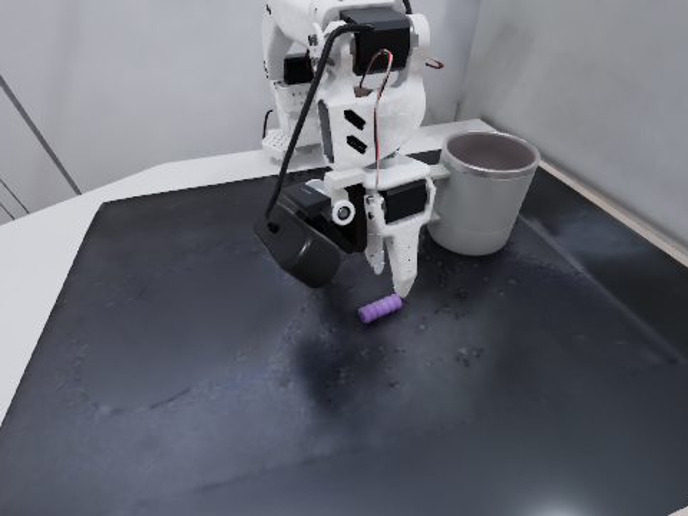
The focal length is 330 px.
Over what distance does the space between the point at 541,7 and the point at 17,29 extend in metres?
0.689

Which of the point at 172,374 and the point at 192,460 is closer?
the point at 192,460

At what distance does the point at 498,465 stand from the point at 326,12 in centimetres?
28.6

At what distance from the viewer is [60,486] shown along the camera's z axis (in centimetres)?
20.5

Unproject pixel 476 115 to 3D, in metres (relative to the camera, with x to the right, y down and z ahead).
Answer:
(0.254, -0.271, 0.611)

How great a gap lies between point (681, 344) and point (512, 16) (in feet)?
1.618

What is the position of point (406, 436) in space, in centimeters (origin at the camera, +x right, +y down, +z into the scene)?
(4.2, 12.0, 21.7)

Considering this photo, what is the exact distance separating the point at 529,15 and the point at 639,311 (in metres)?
0.431

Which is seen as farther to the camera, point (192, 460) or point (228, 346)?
point (228, 346)

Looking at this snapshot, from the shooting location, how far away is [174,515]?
192mm

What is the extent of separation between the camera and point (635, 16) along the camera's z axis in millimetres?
332

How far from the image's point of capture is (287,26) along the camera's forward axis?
0.229 m

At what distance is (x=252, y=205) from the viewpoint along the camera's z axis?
0.417 meters

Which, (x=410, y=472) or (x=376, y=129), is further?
(x=410, y=472)

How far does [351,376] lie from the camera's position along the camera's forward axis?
9.79 inches

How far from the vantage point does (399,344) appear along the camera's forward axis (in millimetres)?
267

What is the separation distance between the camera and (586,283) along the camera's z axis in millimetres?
308

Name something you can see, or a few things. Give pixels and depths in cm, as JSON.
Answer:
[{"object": "purple pen grip", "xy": [387, 303], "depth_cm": 28.2}, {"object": "grey cup", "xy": [469, 188], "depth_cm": 29.0}]
